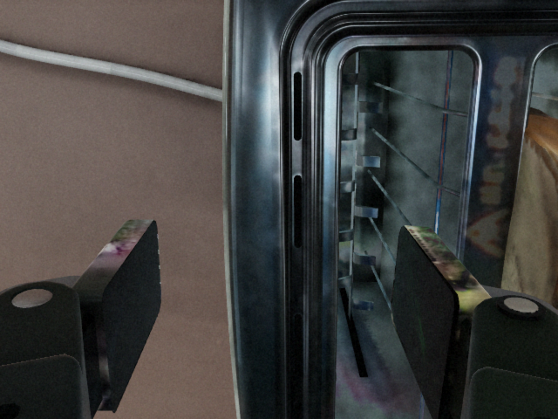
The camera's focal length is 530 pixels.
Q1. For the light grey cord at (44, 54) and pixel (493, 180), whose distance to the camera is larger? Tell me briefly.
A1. That's the light grey cord at (44, 54).

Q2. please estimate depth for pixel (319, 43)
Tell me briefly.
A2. Roughly 14.2 cm from the viewpoint.

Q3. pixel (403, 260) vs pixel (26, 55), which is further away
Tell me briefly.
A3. Pixel (26, 55), by depth.

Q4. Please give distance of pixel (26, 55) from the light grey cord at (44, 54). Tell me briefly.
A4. They're about 1.0 cm apart.

